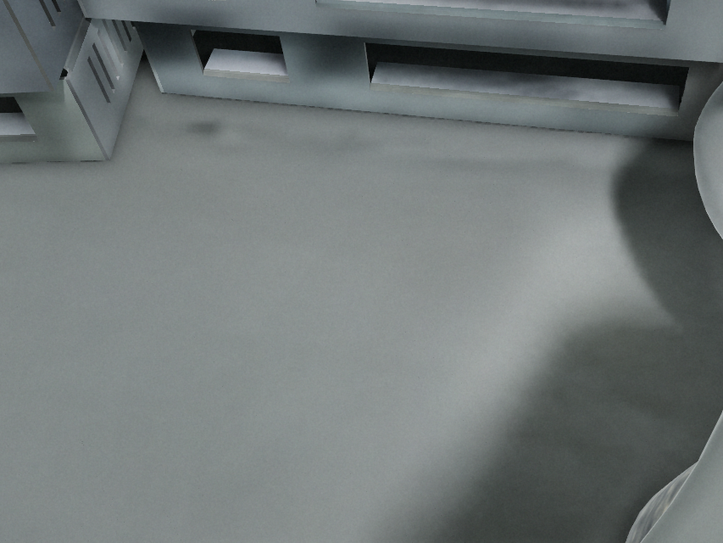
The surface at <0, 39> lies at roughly 170 mm from the camera.
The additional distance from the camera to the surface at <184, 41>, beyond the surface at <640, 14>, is 38 mm.
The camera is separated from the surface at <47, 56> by 178 mm.
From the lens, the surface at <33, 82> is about 179 mm away.
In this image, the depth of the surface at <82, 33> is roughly 193 mm.
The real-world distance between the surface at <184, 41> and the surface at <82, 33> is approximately 22 mm.
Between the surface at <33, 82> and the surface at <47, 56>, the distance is 6 mm.
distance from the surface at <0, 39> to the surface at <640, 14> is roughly 123 mm
